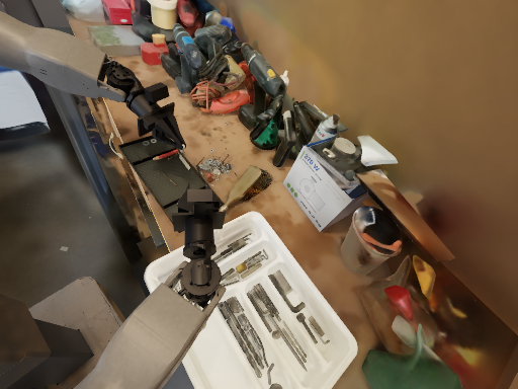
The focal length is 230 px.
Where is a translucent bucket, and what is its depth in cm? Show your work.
Location: (379, 233)
Edge pixels: (353, 216), (382, 262)
Apparent size = √((382 - 353)² + (262 - 216)²) = 54 px
True size ≈ 14.1 cm
Depth = focal length × true size / apparent size = 230 × 14.1 / 54 = 60.1 cm
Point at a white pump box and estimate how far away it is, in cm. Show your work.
Location: (323, 159)
Edge pixels: (298, 204), (372, 138)
Apparent size = √((372 - 298)² + (204 - 138)²) = 99 px
True size ≈ 29.0 cm
Depth = focal length × true size / apparent size = 230 × 29.0 / 99 = 67.4 cm
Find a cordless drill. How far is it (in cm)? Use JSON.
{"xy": [268, 79], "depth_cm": 73.3}
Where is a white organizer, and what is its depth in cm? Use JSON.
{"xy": [214, 364], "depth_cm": 46.5}
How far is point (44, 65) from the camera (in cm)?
46.9
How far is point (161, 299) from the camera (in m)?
0.339
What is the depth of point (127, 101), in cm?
54.5
